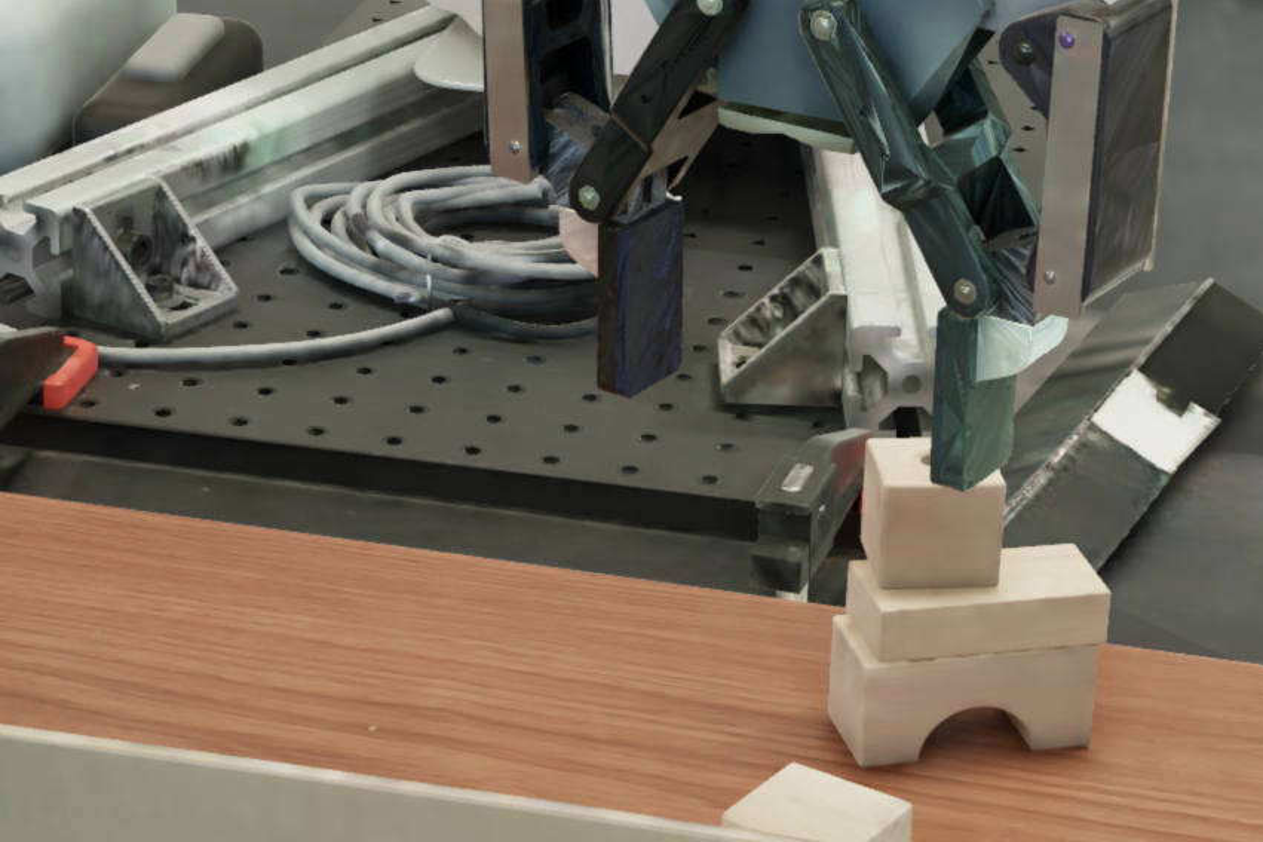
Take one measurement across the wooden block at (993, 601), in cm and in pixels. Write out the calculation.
Real size ≈ 6.6 cm
Edge pixels: (846, 613), (1110, 592)
Apparent size = √((1110 − 846)² + (613 − 592)²) = 265 px
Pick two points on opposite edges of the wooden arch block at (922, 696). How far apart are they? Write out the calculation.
Real size ≈ 6.6 cm
Edge pixels: (829, 689), (1092, 711)
Apparent size = √((1092 − 829)² + (711 − 689)²) = 264 px
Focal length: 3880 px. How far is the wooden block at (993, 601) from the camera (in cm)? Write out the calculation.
Depth = focal length × real size ÷ apparent size = 3880 × 6.6 ÷ 265 = 96.6 cm
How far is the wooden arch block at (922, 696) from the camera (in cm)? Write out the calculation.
Depth = focal length × real size ÷ apparent size = 3880 × 6.6 ÷ 264 = 97.0 cm
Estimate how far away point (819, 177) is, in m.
1.37
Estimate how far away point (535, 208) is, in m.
1.39
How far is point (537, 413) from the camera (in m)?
1.25
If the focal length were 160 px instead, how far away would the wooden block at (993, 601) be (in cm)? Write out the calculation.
Depth = focal length × real size ÷ apparent size = 160 × 6.6 ÷ 265 = 4.0 cm
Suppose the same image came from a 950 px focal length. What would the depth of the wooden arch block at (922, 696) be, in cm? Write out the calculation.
Depth = focal length × real size ÷ apparent size = 950 × 6.6 ÷ 264 = 23.8 cm
